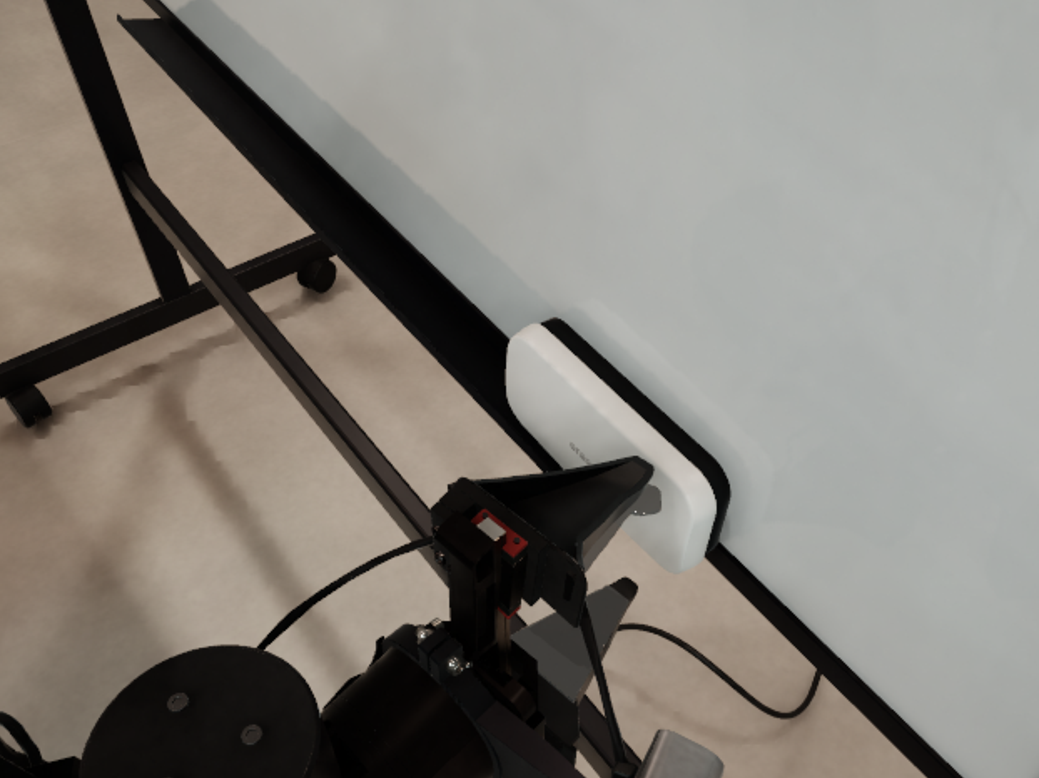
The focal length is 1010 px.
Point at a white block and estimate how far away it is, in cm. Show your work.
Pixel: (557, 403)
Endpoints: (512, 337), (718, 543)
Apparent size = √((718 - 512)² + (543 - 337)²) = 291 px
Actual size ≈ 13.2 cm
Depth = focal length · actual size / apparent size = 1010 · 13.2 / 291 = 45.8 cm
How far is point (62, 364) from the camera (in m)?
1.40
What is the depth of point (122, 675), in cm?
113.2
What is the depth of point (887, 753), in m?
1.07
